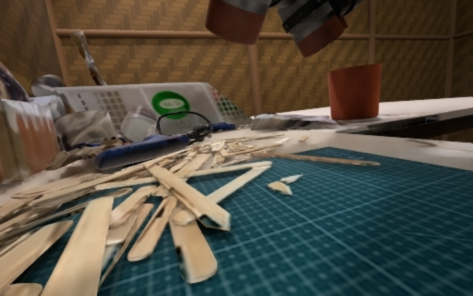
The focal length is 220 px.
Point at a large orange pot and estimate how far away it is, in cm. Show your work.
Location: (355, 93)
Edges: (354, 66), (358, 119)
Span in pixels = √((358 − 354)² + (119 − 66)²) = 53 px
Real span ≈ 10.9 cm
Depth = focal length × real span / span in pixels = 220 × 10.9 / 53 = 45.2 cm
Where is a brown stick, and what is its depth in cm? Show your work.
Location: (283, 156)
Edges: (252, 152), (380, 164)
Span in pixels = √((380 − 252)² + (164 − 152)²) = 129 px
Real span ≈ 11.1 cm
Depth = focal length × real span / span in pixels = 220 × 11.1 / 129 = 18.9 cm
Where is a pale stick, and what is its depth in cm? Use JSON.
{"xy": [83, 260], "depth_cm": 6.3}
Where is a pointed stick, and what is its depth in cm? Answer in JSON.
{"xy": [197, 203], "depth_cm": 10.6}
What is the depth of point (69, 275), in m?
0.057
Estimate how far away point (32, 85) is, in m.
0.542
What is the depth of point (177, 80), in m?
1.391
